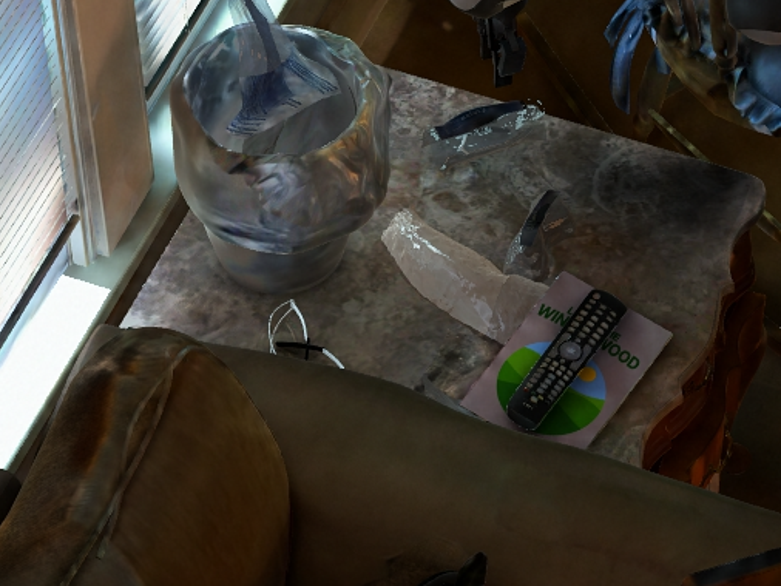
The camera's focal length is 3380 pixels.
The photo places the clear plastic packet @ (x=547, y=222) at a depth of 13 ft.
